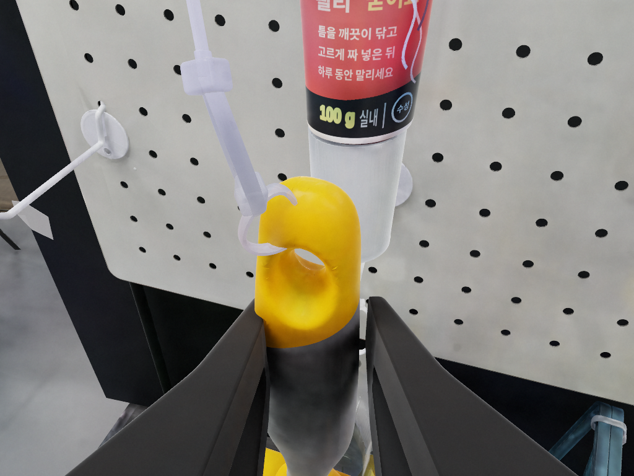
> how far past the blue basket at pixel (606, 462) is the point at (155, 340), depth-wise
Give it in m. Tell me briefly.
About 0.191 metres.
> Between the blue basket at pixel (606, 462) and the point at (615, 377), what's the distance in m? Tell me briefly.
I'd say 0.051 metres.
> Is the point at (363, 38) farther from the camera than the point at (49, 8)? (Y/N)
N.
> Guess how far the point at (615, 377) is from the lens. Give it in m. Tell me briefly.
Its depth is about 0.331 metres.
